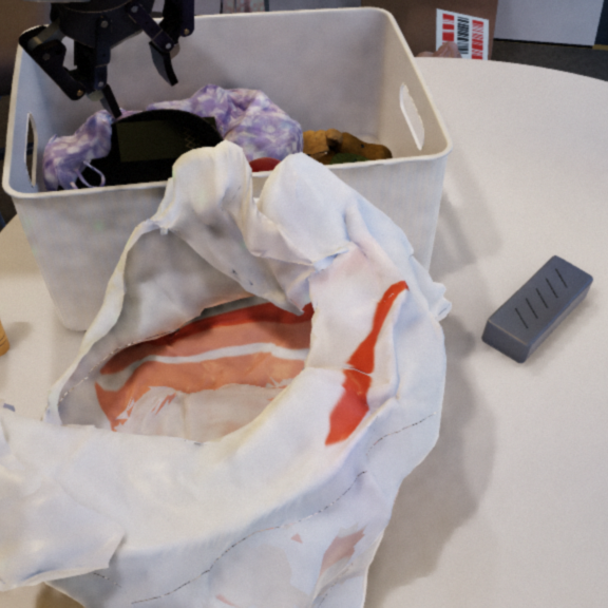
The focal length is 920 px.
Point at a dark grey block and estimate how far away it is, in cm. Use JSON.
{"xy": [521, 336], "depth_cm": 84.9}
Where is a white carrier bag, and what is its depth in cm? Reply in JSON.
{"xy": [286, 308], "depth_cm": 74.4}
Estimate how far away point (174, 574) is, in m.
0.548
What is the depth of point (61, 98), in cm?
98.2
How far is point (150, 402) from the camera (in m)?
0.773
